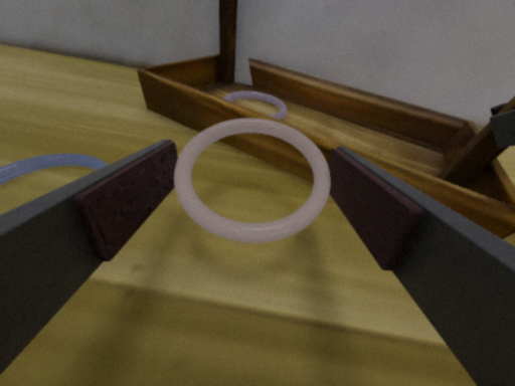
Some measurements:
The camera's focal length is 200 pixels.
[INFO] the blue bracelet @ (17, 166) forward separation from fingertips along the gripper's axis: 2.2 cm.
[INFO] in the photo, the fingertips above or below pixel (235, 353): Above.
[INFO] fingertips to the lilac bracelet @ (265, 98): 17.8 cm.
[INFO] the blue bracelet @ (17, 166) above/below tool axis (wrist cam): Down by 0.9 cm.
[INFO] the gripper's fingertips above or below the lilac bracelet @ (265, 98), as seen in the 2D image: Below.
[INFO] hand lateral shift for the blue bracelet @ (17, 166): Left by 14.4 cm.
